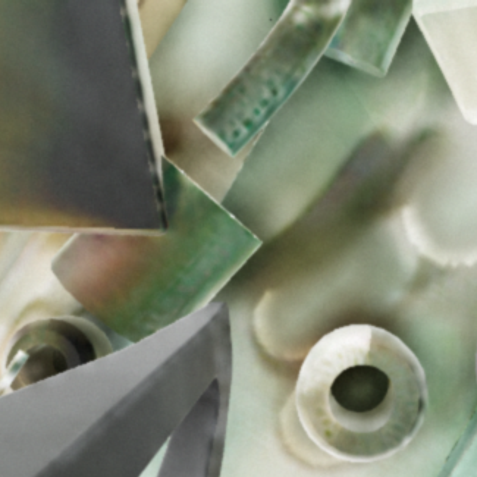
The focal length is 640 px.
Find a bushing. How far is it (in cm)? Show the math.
Location: (350, 445)
Edges: (312, 346), (409, 443)
Apparent span = √((409 − 312)² + (443 − 346)²) = 137 px
Real span ≈ 2.4 cm
Distance = focal length × real span ÷ apparent span = 640 × 2.4 ÷ 137 = 11.2 cm
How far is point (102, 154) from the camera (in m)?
0.103
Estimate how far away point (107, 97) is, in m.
0.102
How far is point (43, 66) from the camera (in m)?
0.102
